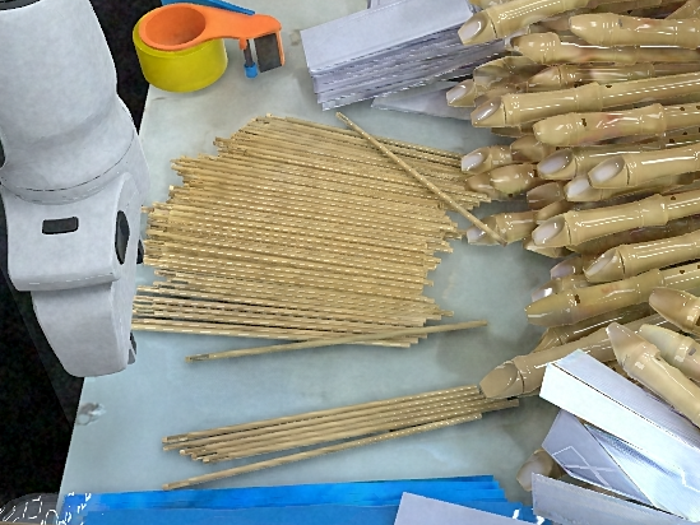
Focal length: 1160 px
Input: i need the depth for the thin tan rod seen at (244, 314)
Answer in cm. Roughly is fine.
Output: about 112 centimeters
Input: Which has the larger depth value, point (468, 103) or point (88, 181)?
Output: point (468, 103)
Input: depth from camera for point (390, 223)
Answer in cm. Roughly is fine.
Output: about 116 centimeters
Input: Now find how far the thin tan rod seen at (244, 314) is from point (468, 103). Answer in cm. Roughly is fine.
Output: about 34 centimeters
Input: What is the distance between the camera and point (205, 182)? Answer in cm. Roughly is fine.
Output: about 122 centimeters
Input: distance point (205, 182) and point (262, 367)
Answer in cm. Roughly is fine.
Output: about 23 centimeters
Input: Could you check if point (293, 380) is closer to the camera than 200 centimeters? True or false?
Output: true
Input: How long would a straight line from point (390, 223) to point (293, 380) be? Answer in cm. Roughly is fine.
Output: about 20 centimeters
